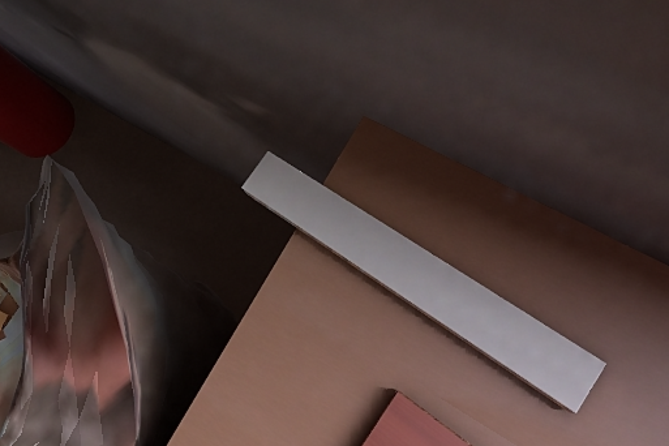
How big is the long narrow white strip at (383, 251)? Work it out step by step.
True span ≈ 27.8 cm
Endpoints: (256, 167), (590, 389)
Span in the image = √((590 − 256)² + (389 − 167)²) = 401 px
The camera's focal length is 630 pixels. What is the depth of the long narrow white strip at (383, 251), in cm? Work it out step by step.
Distance = focal length × true span / span in the image = 630 × 27.8 / 401 = 43.7 cm
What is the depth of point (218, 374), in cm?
48.6
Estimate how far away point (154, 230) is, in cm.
142.3
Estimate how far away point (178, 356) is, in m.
0.80
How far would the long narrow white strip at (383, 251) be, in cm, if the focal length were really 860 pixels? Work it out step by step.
Distance = focal length × true span / span in the image = 860 × 27.8 / 401 = 59.6 cm
